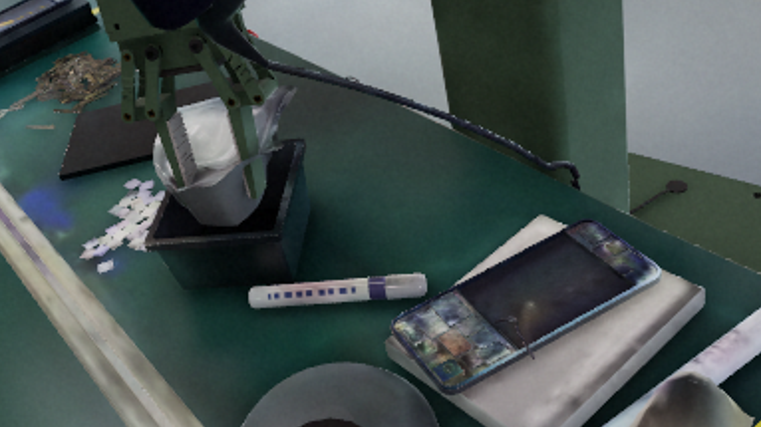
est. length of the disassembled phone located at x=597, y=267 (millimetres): 171
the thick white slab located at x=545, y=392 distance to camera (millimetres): 527
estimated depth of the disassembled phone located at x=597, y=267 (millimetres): 592
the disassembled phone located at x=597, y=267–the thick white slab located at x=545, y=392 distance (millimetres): 109
